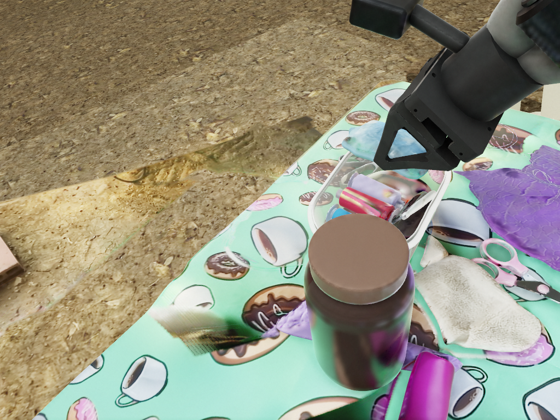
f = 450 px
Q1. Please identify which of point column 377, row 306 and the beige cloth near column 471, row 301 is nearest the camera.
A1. point column 377, row 306

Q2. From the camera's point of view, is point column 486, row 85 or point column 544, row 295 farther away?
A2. point column 544, row 295

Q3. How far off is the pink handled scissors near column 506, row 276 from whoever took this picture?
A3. 415 mm

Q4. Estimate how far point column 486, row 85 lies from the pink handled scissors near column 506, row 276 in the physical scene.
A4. 200 mm

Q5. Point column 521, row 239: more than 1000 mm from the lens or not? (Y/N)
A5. N

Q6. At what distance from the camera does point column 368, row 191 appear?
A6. 460 mm

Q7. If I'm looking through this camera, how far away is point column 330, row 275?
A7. 279 mm

